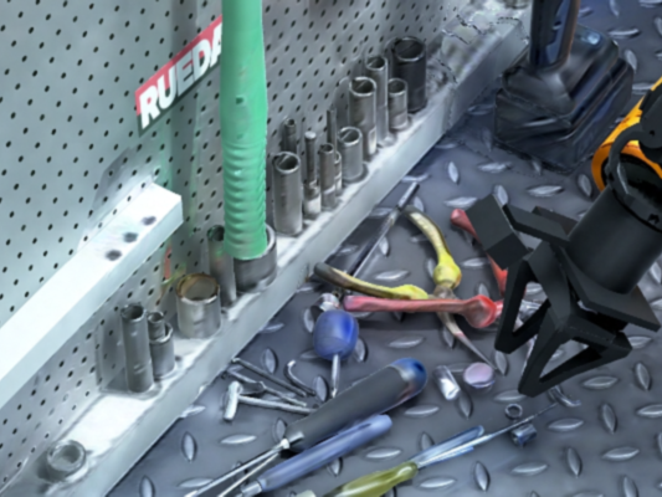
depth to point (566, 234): 5.7 feet
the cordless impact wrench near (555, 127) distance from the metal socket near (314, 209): 0.7 feet
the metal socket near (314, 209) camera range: 6.3 feet
